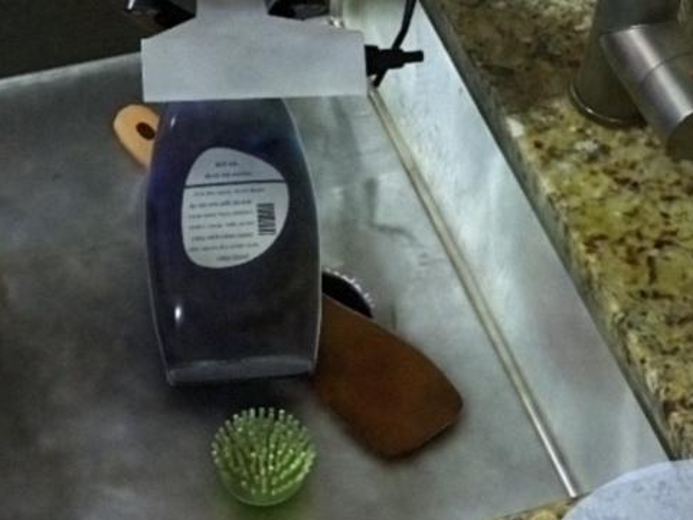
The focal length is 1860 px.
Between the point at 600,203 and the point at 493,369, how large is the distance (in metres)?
0.161

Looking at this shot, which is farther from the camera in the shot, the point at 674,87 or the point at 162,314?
the point at 162,314

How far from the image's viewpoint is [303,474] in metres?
1.131

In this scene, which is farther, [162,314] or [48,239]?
[48,239]

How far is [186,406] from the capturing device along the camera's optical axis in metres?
1.188

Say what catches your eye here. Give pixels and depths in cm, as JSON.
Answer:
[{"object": "blue bottle", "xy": [258, 254], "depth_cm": 118.1}, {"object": "green scrubber", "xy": [265, 468], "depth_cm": 113.2}, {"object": "wooden spatula", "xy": [404, 396], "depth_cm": 119.7}]

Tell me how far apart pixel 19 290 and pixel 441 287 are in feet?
0.926

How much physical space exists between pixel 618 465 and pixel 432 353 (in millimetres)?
181

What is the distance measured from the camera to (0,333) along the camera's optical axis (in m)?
1.208

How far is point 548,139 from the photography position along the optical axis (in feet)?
3.740

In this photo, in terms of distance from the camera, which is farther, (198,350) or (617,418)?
(198,350)

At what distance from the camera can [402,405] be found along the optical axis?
46.95 inches

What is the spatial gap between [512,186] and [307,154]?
0.731ft

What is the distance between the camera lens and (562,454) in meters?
1.172

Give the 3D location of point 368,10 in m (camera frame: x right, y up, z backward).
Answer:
(0.016, 0.179, -1.341)

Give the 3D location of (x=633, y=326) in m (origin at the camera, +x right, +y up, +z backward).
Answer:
(0.162, -0.037, -1.054)

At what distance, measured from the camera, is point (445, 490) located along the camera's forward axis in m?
1.161

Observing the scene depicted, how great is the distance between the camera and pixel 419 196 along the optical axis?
130.8cm
